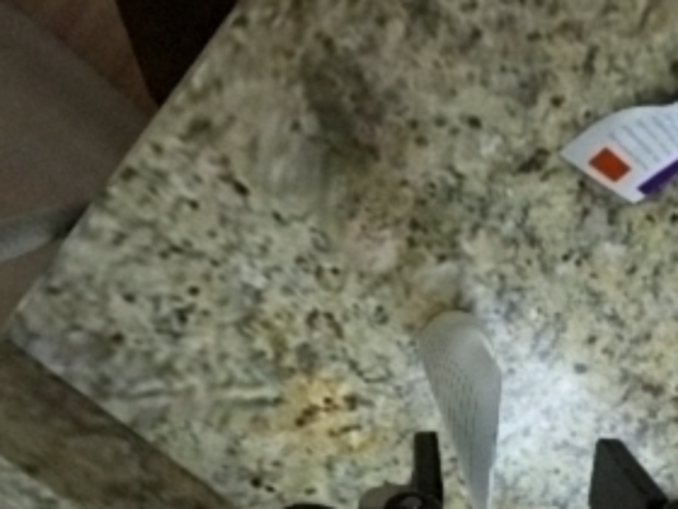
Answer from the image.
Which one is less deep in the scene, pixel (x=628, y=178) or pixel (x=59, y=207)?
pixel (x=628, y=178)
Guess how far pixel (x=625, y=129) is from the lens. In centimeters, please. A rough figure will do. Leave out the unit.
29
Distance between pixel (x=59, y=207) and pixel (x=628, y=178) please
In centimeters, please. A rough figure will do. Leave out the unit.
29
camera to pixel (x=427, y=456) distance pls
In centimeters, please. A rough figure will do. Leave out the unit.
14
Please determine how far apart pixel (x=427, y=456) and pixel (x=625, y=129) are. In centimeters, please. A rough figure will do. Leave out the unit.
22
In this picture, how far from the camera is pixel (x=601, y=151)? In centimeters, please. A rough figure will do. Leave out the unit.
29
